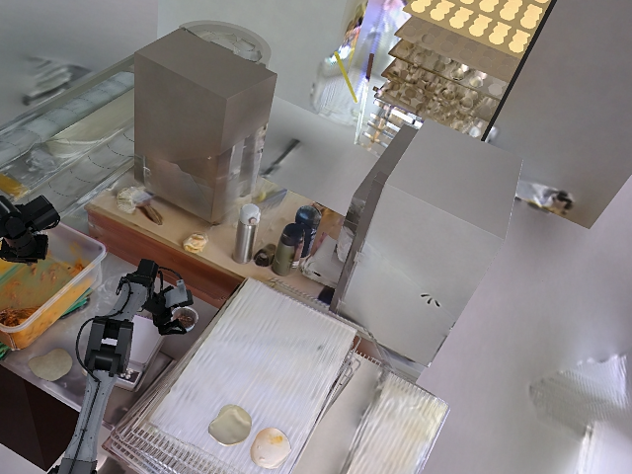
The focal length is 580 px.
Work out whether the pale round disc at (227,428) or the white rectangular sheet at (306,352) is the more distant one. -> white rectangular sheet
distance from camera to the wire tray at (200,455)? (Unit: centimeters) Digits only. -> 143
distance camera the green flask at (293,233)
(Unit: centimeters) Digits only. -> 183
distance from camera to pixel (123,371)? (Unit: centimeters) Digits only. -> 137
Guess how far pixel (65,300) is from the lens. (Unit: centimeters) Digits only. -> 168
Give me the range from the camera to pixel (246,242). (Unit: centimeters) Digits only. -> 188
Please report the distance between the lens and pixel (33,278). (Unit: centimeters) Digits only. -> 177
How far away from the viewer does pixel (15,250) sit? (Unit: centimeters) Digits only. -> 138
